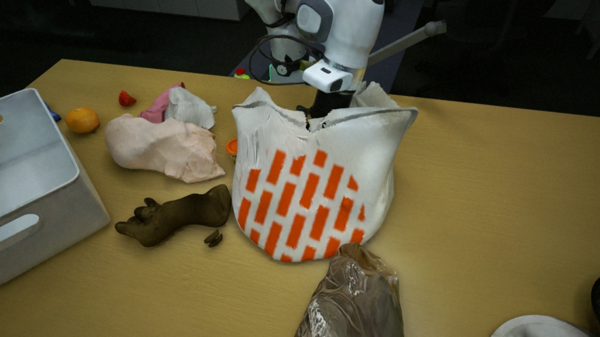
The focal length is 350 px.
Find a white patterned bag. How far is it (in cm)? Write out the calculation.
Location: (308, 203)
Endpoints: (234, 172), (393, 171)
Apparent span = sqrt((393 - 234)^2 + (172 - 171)^2) = 159 px
Real span ≈ 31.3 cm
Depth = focal length * real span / apparent span = 350 * 31.3 / 159 = 68.9 cm
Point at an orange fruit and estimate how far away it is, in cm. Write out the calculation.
Location: (76, 120)
Endpoints: (77, 107), (86, 132)
Apparent span = sqrt((86 - 77)^2 + (132 - 107)^2) = 27 px
Real span ≈ 6.9 cm
Depth = focal length * real span / apparent span = 350 * 6.9 / 27 = 89.4 cm
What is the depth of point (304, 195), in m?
0.67
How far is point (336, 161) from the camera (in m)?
0.67
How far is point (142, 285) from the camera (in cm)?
66.0
